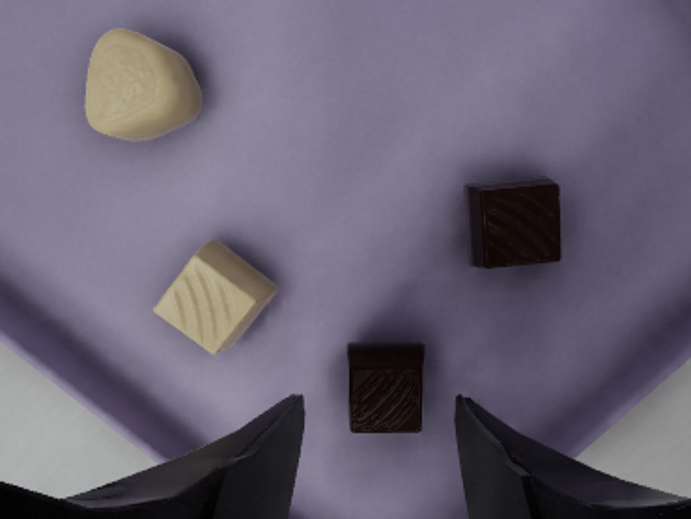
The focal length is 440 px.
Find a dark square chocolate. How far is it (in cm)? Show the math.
Pixel: (396, 385)
Edge pixels: (385, 342), (385, 432)
Apparent span = 432 - 342 = 90 px
True span: about 2.8 cm
Depth = focal length * true span / apparent span = 440 * 2.8 / 90 = 13.7 cm
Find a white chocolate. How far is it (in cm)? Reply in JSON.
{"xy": [169, 92], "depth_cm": 11.8}
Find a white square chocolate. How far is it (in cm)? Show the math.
Pixel: (221, 299)
Edge pixels: (187, 335), (244, 261)
Apparent span = sqrt((244 - 187)^2 + (335 - 261)^2) = 93 px
True span: about 2.8 cm
Depth = focal length * true span / apparent span = 440 * 2.8 / 93 = 13.2 cm
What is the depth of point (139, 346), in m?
0.148
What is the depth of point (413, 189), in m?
0.139
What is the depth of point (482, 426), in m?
0.099
